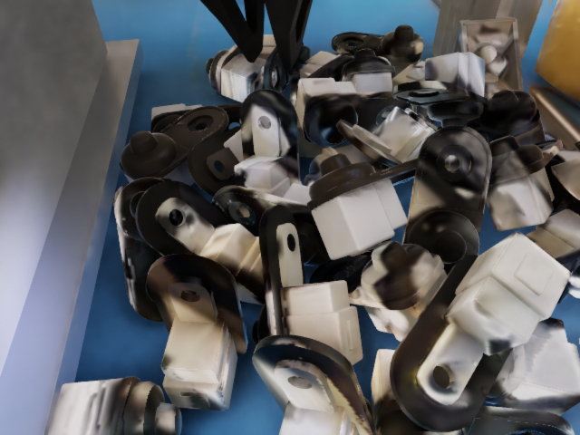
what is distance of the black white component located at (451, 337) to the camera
12.4cm
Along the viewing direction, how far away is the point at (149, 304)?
16.9cm
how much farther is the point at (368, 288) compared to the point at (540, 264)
2.6cm
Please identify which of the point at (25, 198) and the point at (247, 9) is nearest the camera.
the point at (25, 198)
